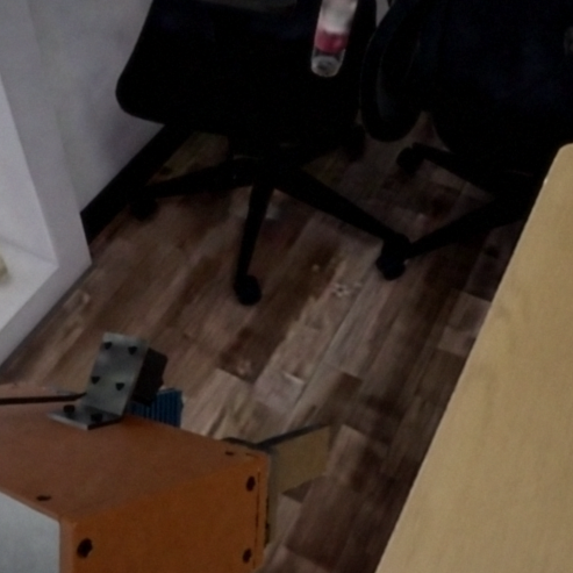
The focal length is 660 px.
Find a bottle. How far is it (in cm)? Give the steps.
Position in the image: (336, 36)
Opposite edges: (320, 7), (354, 14)
Apparent span = √((354 − 320)² + (14 − 7)²) = 35 px
True span ≈ 5.9 cm
Distance = focal length × true span / apparent span = 660 × 5.9 / 35 = 111.3 cm
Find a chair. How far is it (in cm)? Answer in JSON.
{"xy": [235, 30], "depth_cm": 102.0}
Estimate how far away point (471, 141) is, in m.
1.127
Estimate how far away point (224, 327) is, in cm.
146.2
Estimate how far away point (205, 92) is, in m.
1.201
